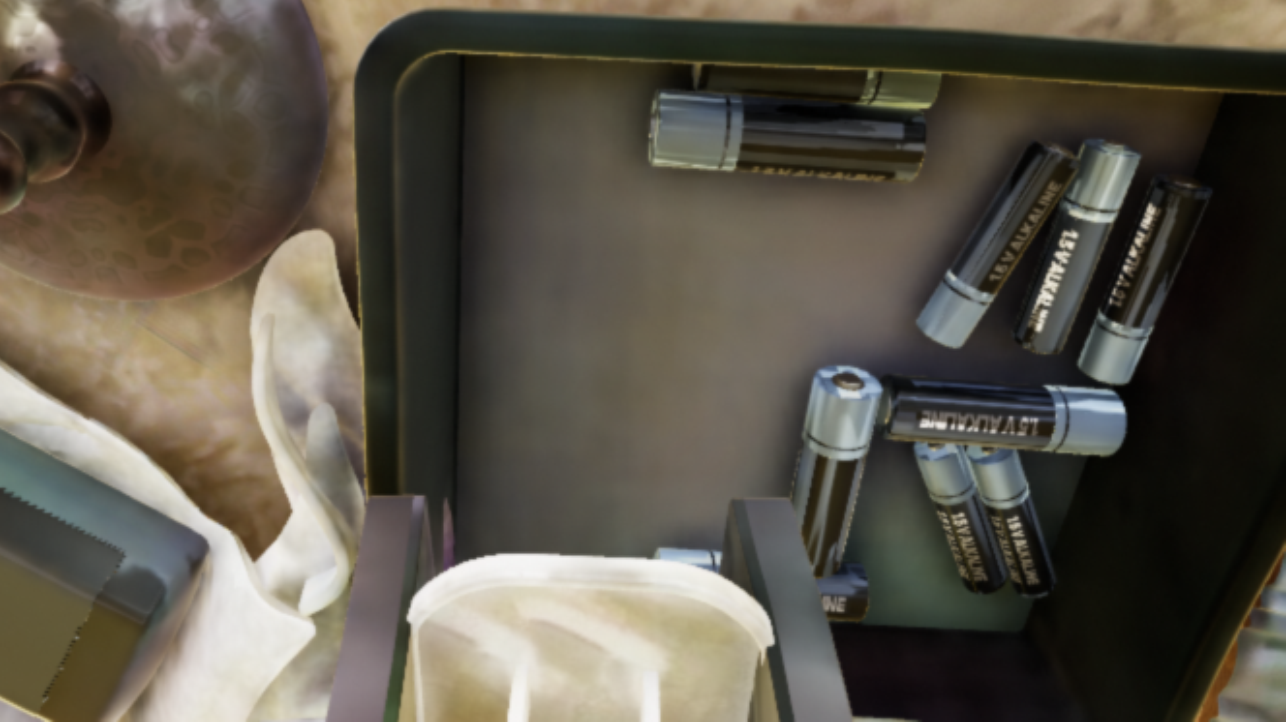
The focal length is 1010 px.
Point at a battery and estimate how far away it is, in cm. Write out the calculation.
Position in the image: (982, 405)
Endpoints: (999, 447), (1004, 383)
Size in pixels = √((1004 - 999)² + (447 - 383)²) = 64 px
True size ≈ 1.4 cm
Depth = focal length × true size / size in pixels = 1010 × 1.4 / 64 = 22.1 cm
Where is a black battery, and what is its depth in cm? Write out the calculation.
Position in the image: (835, 426)
Endpoints: (796, 463), (859, 478)
Size in pixels = √((859 - 796)² + (478 - 463)²) = 65 px
True size ≈ 1.4 cm
Depth = focal length × true size / size in pixels = 1010 × 1.4 / 65 = 21.8 cm
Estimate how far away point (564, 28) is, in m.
0.143
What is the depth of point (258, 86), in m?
0.191
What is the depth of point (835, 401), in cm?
21.0
